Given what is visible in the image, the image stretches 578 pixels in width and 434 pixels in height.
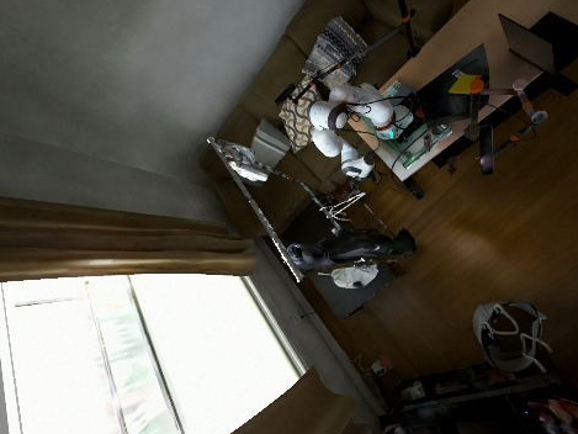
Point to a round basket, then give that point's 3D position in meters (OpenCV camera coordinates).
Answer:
(482, 329), at (1.222, 0.712, 1.587)

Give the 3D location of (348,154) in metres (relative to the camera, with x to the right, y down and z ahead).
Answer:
(0.345, -0.357, 1.490)

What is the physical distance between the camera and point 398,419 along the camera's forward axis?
1.586 m

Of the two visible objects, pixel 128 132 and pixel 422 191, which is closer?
pixel 422 191

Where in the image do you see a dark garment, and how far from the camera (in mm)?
(376, 245), 941 mm

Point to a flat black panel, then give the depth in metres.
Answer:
(436, 94), 1.403 metres

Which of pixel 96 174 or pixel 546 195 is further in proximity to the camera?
pixel 96 174

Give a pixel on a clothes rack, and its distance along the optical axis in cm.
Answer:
(302, 269), 90.2 cm

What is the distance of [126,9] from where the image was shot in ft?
5.677

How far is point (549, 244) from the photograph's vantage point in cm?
169.5

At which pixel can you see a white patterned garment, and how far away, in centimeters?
[236, 163], 122.4 centimeters

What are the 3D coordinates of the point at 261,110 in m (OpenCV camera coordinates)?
(-0.239, -0.959, 2.354)

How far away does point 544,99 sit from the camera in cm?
180.8

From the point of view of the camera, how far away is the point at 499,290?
1.808 m

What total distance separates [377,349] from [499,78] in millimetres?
2112

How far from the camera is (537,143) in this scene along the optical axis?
1.795 m

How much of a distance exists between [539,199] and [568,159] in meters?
0.303

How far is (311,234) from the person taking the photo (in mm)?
2217

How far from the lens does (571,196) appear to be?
1.666 m

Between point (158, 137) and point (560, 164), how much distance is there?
3151 millimetres

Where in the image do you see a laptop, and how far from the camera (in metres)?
(535, 42), 1.073 metres

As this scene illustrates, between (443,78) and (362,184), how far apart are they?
117.9cm

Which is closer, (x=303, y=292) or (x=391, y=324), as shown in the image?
(x=391, y=324)
